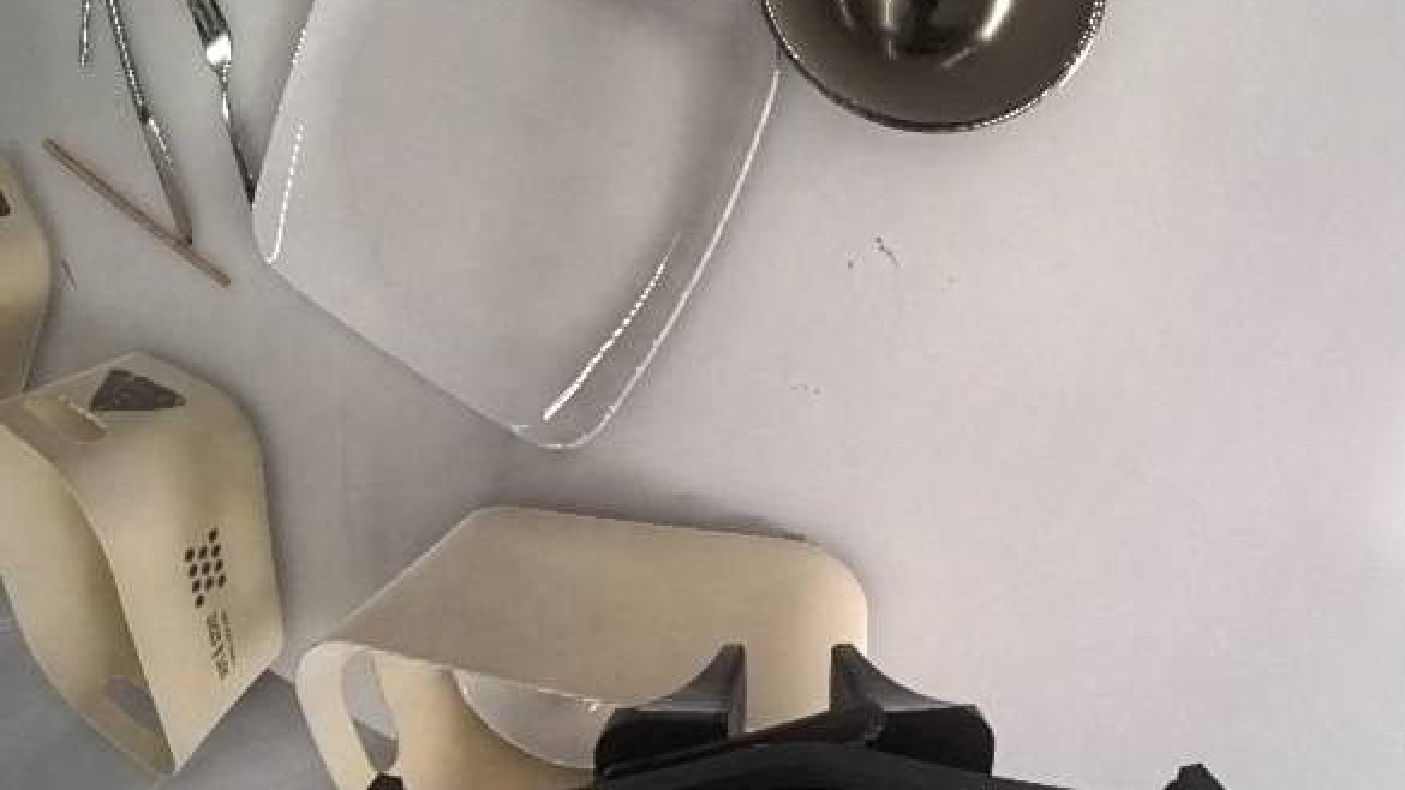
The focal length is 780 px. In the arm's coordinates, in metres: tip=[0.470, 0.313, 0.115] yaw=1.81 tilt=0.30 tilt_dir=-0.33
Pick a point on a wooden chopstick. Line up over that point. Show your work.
Wooden chopstick: pixel (188, 253)
Spot straight below the gripper: (838, 438)
Offset right in the picture ~ -0.389 m
Offset up in the picture ~ 0.085 m
Picture right, in the arm's axes = (cos(yaw), sin(yaw)) = (cos(1.81), sin(1.81)) = (-0.237, 0.972)
Picture up, in the arm's axes = (-sin(yaw), cos(yaw)) = (-0.972, -0.237)
Move = offset right * picture right + offset up * picture up = -0.389 * (-0.237, 0.972) + 0.085 * (-0.972, -0.237) = (0.010, -0.398) m
New position = tip + move = (0.470, 0.313) + (0.010, -0.398) = (0.480, -0.085) m
Length of the move = sqrt(0.010**2 + (-0.398)**2) = 0.398 m
Already lined up (within 0.02 m)? 0.398 >= 0.02, so no
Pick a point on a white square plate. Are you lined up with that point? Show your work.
White square plate: pixel (421, 121)
Spot straight below the gripper: (838, 438)
Offset right in the picture ~ -0.197 m
Offset up in the picture ~ 0.148 m
Picture right, in the arm's axes = (cos(yaw), sin(yaw)) = (cos(1.81), sin(1.81)) = (-0.237, 0.972)
Picture up, in the arm's axes = (-sin(yaw), cos(yaw)) = (-0.972, -0.237)
Move = offset right * picture right + offset up * picture up = -0.197 * (-0.237, 0.972) + 0.148 * (-0.972, -0.237) = (-0.097, -0.227) m
New position = tip + move = (0.470, 0.313) + (-0.097, -0.227) = (0.373, 0.086) m
Length of the move = sqrt((-0.097)**2 + (-0.227)**2) = 0.247 m
Lined up (within 0.02 m)? 0.247 >= 0.02, so no
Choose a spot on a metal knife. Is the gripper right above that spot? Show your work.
Metal knife: pixel (183, 214)
Spot straight below the gripper: (838, 438)
Offset right in the picture ~ -0.391 m
Offset up in the picture ~ 0.108 m
Picture right, in the arm's axes = (cos(yaw), sin(yaw)) = (cos(1.81), sin(1.81)) = (-0.237, 0.972)
Picture up, in the arm's axes = (-sin(yaw), cos(yaw)) = (-0.972, -0.237)
Move = offset right * picture right + offset up * picture up = -0.391 * (-0.237, 0.972) + 0.108 * (-0.972, -0.237) = (-0.012, -0.406) m
New position = tip + move = (0.470, 0.313) + (-0.012, -0.406) = (0.458, -0.093) m
Length of the move = sqrt((-0.012)**2 + (-0.406)**2) = 0.406 m
Lined up (within 0.02 m)? 0.406 >= 0.02, so no
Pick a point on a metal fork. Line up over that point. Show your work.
Metal fork: pixel (214, 56)
Spot straight below the gripper: (838, 438)
Offset right in the picture ~ -0.351 m
Offset up in the picture ~ 0.199 m
Picture right, in the arm's axes = (cos(yaw), sin(yaw)) = (cos(1.81), sin(1.81)) = (-0.237, 0.972)
Picture up, in the arm's axes = (-sin(yaw), cos(yaw)) = (-0.972, -0.237)
Move = offset right * picture right + offset up * picture up = -0.351 * (-0.237, 0.972) + 0.199 * (-0.972, -0.237) = (-0.110, -0.388) m
New position = tip + move = (0.470, 0.313) + (-0.110, -0.388) = (0.360, -0.075) m
Length of the move = sqrt((-0.110)**2 + (-0.388)**2) = 0.403 m
Already lined up (within 0.02 m)? 0.403 >= 0.02, so no
